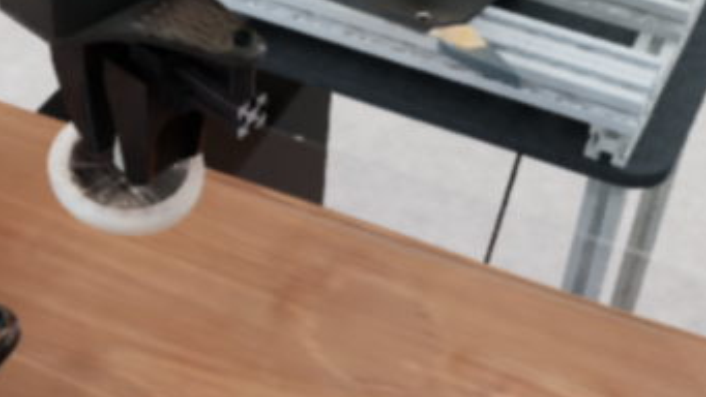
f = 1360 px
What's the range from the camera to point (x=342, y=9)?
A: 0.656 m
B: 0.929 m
A: 0.656 m
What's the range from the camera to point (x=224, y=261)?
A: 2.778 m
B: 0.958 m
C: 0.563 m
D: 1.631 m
C: 0.563 m
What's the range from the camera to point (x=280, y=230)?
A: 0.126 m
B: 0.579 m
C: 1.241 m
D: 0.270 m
B: 0.579 m
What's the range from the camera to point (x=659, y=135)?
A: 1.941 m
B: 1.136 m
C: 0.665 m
C: 0.665 m
